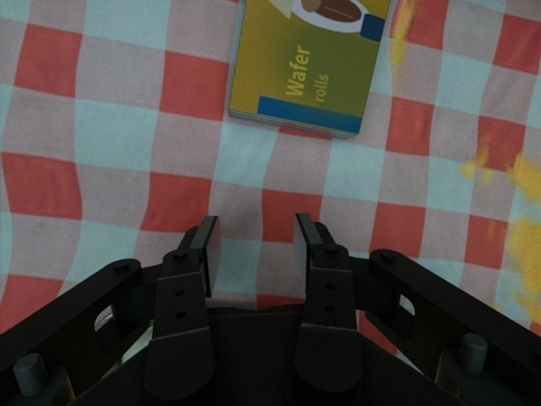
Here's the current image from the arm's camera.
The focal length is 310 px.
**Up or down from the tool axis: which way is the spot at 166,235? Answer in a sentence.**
To aim directly at the spot at 166,235, the end effector must shift, in its own frame, down.

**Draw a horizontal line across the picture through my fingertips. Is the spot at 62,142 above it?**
Yes.

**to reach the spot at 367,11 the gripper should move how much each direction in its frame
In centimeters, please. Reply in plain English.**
7.6 centimeters to the right, 11.7 centimeters up and 9.9 centimeters forward, gripper frame.

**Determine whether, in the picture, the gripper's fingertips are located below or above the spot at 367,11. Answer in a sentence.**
The gripper's fingertips appear below the spot at 367,11 in the picture.

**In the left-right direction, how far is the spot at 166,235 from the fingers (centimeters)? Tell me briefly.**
Approximately 6.5 centimeters to the left.

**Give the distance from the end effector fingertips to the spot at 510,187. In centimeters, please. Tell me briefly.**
Something like 23.6 centimeters.

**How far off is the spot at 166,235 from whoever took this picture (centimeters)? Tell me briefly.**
Maybe 22.4 centimeters.

